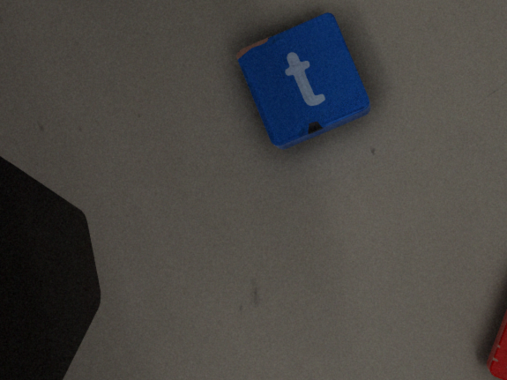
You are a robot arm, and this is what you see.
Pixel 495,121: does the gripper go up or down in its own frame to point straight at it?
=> down
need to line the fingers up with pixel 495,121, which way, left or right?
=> right
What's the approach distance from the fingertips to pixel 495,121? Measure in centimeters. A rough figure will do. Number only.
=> 14
